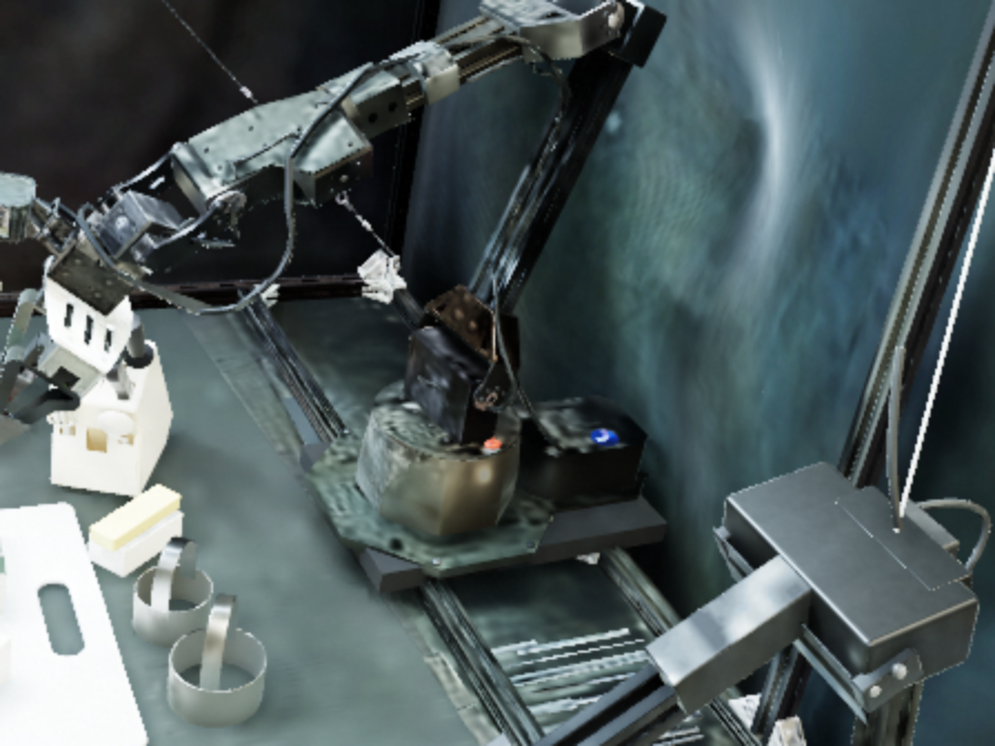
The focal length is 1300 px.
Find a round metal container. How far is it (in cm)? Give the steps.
Pixel: (156, 580)
Edges: (135, 587), (212, 596)
Apparent size = √((212 − 135)² + (596 − 587)²) = 78 px
Physical size ≈ 5.6 cm
Distance = focal length × physical size / apparent size = 1300 × 5.6 / 78 = 93.3 cm
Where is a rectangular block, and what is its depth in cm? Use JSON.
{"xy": [145, 551], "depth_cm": 100.7}
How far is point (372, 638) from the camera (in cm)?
98.2
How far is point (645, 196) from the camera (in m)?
1.160
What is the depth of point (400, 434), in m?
1.034
